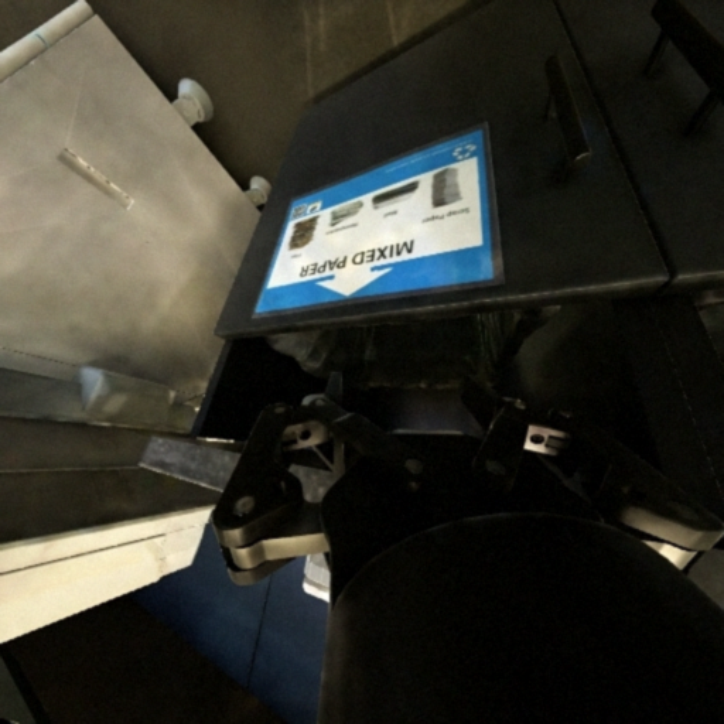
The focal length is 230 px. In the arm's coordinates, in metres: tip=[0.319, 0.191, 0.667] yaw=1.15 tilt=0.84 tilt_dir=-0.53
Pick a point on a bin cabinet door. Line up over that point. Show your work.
Bin cabinet door: pixel (518, 176)
Spot straight below the gripper: (428, 1)
Gap right in the picture ≈ 0.097 m
Gap up in the picture ≈ 0.023 m (measured parallel to the ground, though from here the point appears below the landing spot)
Picture right, in the arm's axes = (cos(yaw), sin(yaw)) = (cos(1.15), sin(1.15)) = (0.408, 0.913)
Picture up, in the arm's axes = (-sin(yaw), cos(yaw)) = (-0.913, 0.408)
Move = gap right × picture right + gap up × picture up = 0.097 × (0.408, 0.913) + 0.023 × (-0.913, 0.408) = (0.019, 0.098) m
Target = tip + move = (0.319, 0.191) + (0.019, 0.098) = (0.338, 0.289) m
Distance to move = √(0.019² + 0.098²) = 0.100 m
Lined up before the move (within 0.02 m)? 0.100 ≥ 0.02, so no
